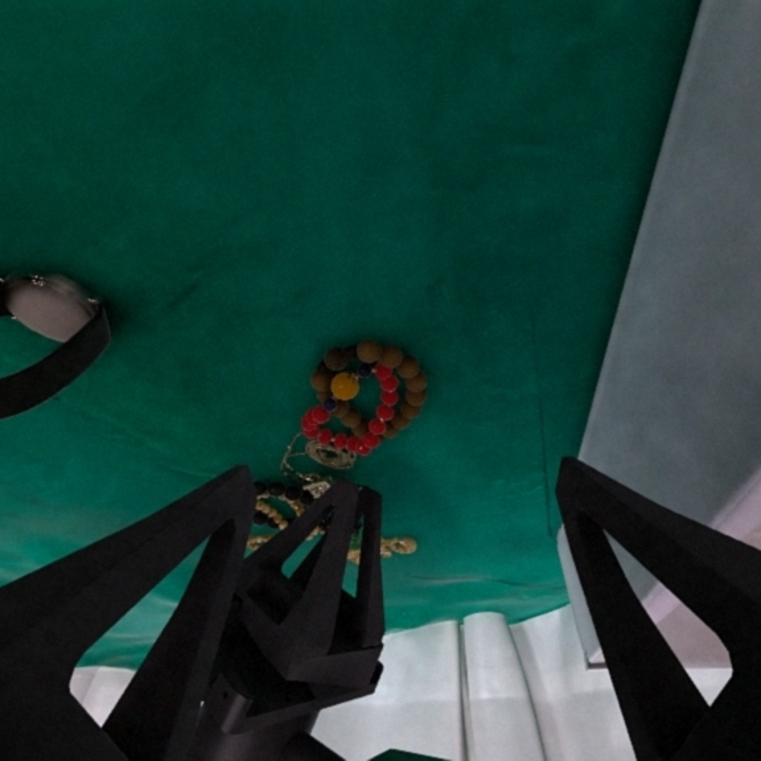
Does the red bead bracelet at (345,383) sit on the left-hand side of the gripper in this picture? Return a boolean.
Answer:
true
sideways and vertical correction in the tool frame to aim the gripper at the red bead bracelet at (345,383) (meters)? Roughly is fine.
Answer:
Go 0.03 m left and 0.02 m down.
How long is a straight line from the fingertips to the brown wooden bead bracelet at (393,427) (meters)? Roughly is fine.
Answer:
Looks like 0.13 m.
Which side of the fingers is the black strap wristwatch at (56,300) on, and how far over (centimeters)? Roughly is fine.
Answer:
Something like 15 cm left.
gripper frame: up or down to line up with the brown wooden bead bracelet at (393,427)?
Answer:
The gripper should go down.
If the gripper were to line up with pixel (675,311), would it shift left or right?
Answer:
Right, no doubt.
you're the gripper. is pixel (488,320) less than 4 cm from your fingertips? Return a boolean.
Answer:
false
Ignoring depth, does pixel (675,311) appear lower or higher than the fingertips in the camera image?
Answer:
In the camera image, pixel (675,311) appears higher than the fingertips.
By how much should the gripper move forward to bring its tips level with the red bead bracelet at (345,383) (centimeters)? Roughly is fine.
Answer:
Around 9 cm forward.
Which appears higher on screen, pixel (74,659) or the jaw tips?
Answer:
The jaw tips are higher in the picture.
